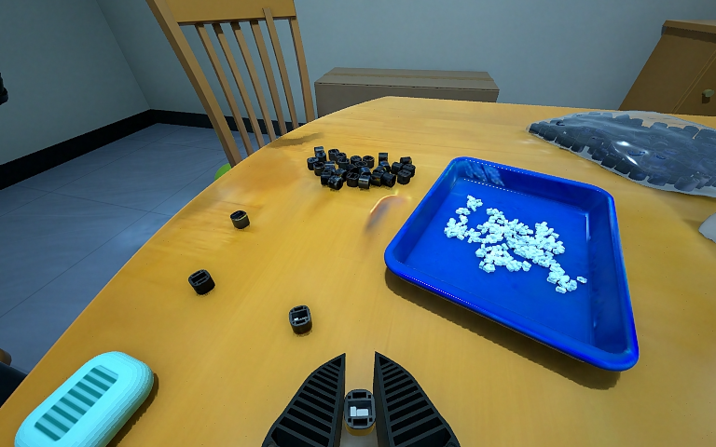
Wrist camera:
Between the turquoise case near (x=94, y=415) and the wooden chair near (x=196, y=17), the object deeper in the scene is the wooden chair.
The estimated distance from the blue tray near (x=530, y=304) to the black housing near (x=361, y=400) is 0.154 m.
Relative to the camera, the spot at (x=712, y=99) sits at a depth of 1.151 m.
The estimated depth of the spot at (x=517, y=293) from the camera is 0.211 m.
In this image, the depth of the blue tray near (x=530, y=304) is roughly 0.204 m.
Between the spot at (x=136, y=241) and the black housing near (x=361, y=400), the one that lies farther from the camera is the spot at (x=136, y=241).
